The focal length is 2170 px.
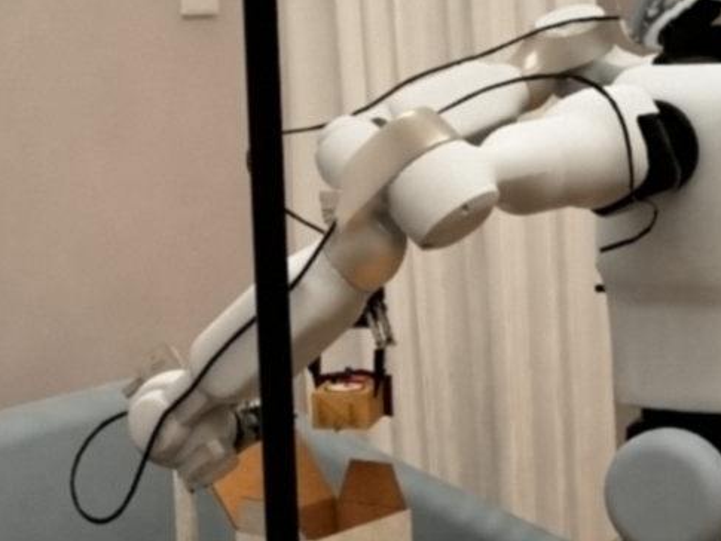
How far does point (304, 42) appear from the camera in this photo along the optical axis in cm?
376.5

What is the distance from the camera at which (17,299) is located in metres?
3.195

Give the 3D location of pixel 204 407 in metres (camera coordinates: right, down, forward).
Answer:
(-0.146, 0.129, 2.035)

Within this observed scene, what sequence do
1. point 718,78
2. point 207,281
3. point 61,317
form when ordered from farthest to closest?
point 207,281
point 61,317
point 718,78

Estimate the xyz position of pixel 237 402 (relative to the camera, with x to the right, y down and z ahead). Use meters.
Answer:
(-0.115, 0.123, 2.027)

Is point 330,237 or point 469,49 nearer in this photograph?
point 330,237

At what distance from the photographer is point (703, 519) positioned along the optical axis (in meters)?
2.303

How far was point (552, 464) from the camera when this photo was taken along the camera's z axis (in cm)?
360.8

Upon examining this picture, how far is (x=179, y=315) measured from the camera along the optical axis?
138.91 inches

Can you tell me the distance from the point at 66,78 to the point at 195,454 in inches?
52.54

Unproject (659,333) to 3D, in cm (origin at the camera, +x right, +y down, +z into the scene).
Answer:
(32.2, 6.8, 235.4)

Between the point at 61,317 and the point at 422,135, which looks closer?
the point at 422,135

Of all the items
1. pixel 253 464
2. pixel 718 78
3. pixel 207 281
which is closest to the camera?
pixel 718 78

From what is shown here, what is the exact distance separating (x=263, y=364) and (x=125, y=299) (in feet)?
5.524

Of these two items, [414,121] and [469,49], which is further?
[469,49]

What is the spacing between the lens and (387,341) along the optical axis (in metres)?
2.624

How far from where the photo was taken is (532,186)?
200.9cm

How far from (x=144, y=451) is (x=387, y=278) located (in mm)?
297

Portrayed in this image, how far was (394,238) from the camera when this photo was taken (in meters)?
1.952

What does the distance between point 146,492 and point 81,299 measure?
366 millimetres

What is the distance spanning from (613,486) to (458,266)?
135.8 centimetres

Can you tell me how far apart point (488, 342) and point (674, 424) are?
4.285 feet

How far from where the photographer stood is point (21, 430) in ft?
9.554
